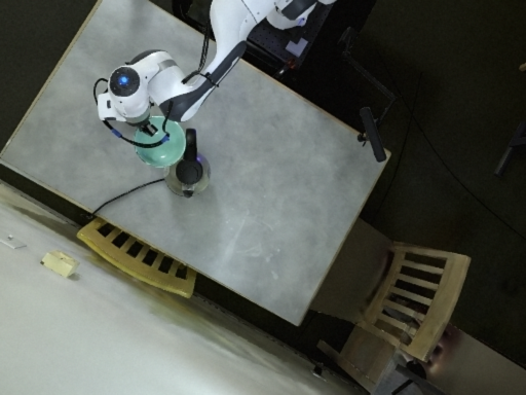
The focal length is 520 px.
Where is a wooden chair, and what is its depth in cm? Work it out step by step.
Pixel: (342, 294)
Edge pixels: (370, 333), (411, 243)
Span in pixels = sqrt((411 - 370)^2 + (333 - 243)^2) = 99 px
True span: about 41.3 cm
Distance = focal length * true span / span in pixels = 520 * 41.3 / 99 = 216.9 cm
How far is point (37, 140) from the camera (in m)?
1.763
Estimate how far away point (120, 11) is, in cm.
182.9
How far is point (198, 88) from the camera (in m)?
1.212
